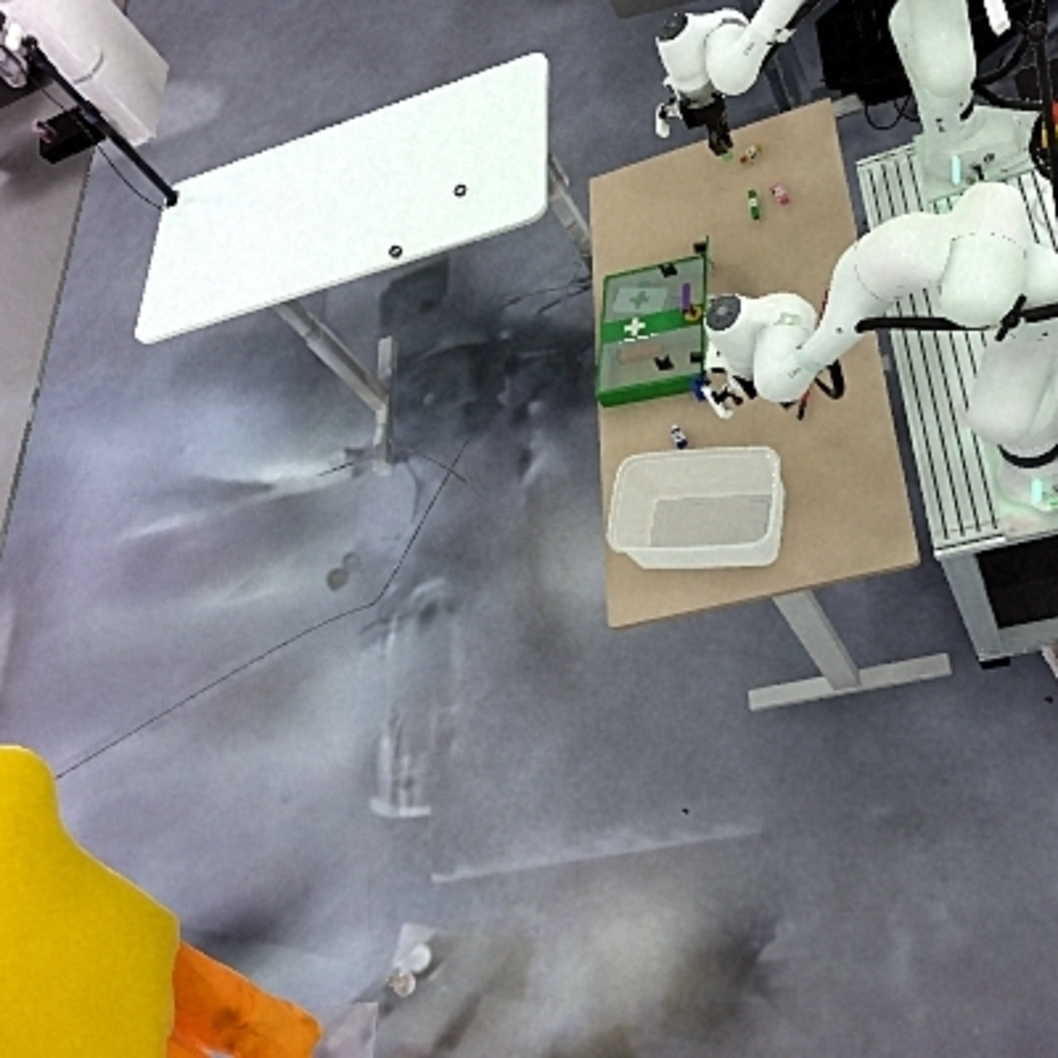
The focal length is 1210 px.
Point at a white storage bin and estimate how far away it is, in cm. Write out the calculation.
Position in the image: (673, 511)
Edges: (610, 507), (782, 507)
Size in the image = 782 - 610 = 172 px
Actual size ≈ 33.0 cm
Depth = focal length × actual size / size in the image = 1210 × 33.0 / 172 = 232.2 cm
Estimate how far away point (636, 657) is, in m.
3.29
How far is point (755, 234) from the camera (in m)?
2.65
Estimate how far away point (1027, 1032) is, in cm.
253.4
